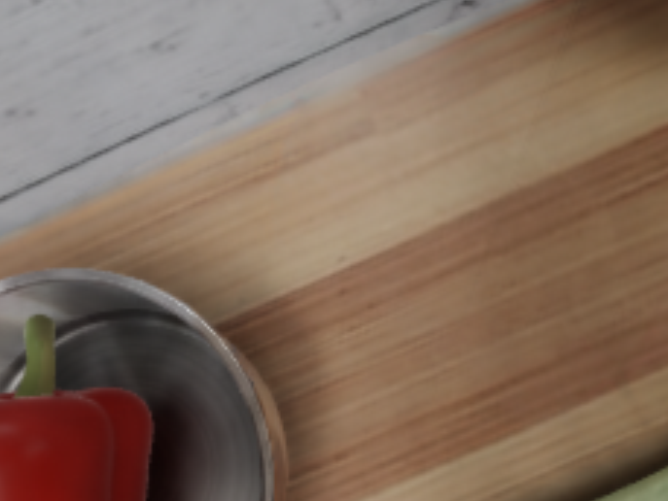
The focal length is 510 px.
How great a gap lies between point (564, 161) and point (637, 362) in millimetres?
58

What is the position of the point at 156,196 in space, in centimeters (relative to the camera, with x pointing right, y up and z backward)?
(-4.9, 1.3, -16.3)

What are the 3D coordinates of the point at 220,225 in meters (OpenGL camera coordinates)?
(-0.030, 0.005, -0.156)

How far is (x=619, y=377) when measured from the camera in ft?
0.40

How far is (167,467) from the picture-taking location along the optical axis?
5.44 inches

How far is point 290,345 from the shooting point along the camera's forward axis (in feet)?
0.47

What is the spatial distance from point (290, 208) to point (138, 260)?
0.151 feet

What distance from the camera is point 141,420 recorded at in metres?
0.12

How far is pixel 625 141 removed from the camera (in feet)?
0.45

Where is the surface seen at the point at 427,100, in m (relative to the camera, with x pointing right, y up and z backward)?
(0.028, 0.040, -0.154)

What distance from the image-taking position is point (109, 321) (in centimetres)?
15.3

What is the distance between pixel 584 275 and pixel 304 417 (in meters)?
0.09

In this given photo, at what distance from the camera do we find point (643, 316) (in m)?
0.12

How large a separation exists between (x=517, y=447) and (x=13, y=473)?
4.33 inches

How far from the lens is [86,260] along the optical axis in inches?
6.36

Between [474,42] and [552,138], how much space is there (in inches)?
1.42

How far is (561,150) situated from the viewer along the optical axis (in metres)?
0.14

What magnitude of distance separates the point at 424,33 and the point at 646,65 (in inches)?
2.47
